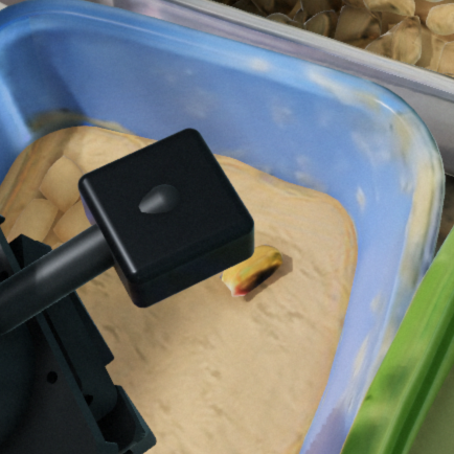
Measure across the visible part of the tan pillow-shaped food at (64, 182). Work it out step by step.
True size ≈ 2.7 cm
Edge pixels: (49, 201), (78, 166)
Size in the image = √((78 - 49)² + (201 - 166)²) = 45 px
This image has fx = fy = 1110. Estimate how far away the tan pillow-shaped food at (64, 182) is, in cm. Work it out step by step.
Depth = focal length · true size / size in the image = 1110 · 2.7 / 45 = 66.6 cm
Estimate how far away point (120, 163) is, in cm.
33.7
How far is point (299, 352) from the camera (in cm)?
60.7
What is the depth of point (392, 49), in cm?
66.4
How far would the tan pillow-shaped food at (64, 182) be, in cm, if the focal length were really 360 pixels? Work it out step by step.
Depth = focal length · true size / size in the image = 360 · 2.7 / 45 = 21.6 cm
